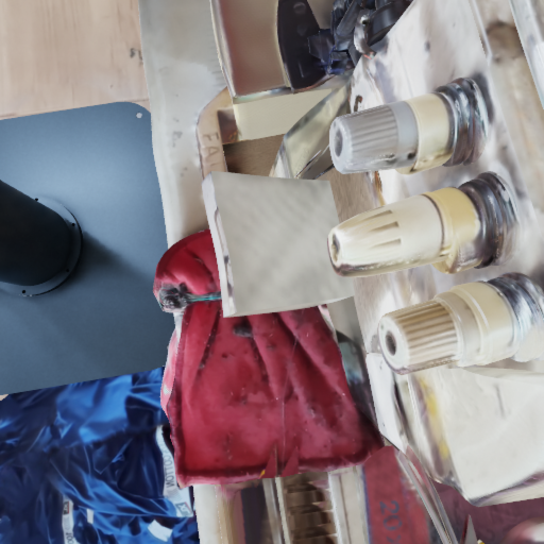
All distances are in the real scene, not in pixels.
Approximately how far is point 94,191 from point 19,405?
540 mm

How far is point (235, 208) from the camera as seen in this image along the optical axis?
0.235 meters

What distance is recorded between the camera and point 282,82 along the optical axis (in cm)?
23.8

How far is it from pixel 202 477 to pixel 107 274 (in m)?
0.632

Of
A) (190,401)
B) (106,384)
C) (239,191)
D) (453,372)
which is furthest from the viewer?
(106,384)

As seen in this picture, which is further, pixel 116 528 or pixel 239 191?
pixel 116 528

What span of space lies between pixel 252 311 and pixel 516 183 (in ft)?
0.457

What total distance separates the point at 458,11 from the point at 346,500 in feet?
0.901

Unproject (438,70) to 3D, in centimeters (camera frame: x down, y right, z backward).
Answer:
(-6.6, 5.4, -14.8)

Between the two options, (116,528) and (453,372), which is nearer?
(453,372)

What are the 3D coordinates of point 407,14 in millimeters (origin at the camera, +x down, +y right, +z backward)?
(-90, 47, -158)

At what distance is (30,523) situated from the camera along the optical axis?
0.884 m

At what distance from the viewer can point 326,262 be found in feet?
0.835

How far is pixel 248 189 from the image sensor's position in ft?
0.792

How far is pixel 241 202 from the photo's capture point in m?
0.238

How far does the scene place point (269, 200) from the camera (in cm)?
24.6

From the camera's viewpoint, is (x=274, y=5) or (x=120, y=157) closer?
(x=274, y=5)

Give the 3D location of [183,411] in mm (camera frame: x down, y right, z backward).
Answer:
(92, -58, -297)

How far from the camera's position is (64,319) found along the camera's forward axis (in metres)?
0.836

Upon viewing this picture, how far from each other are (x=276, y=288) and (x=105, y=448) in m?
0.775

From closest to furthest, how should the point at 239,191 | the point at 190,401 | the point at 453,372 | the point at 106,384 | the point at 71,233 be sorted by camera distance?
1. the point at 453,372
2. the point at 239,191
3. the point at 190,401
4. the point at 71,233
5. the point at 106,384

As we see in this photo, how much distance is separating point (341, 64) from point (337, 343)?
0.550ft

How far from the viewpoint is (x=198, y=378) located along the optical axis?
0.295 m
